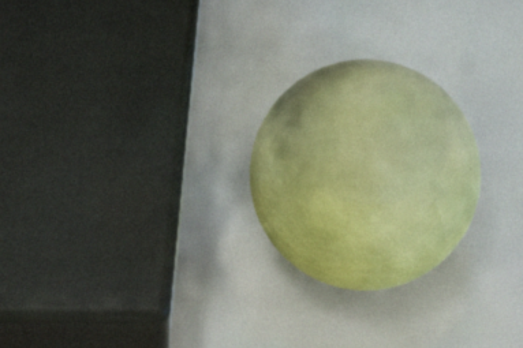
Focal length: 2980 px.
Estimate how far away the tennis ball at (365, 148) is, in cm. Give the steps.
Physical size ≈ 6.4 cm
Edges: (365, 59), (365, 290)
Size in pixels = 290 − 59 = 231 px
Distance = focal length × physical size ÷ size in pixels = 2980 × 6.4 ÷ 231 = 82.6 cm
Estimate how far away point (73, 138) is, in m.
0.818
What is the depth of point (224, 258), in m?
0.858
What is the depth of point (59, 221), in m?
0.804
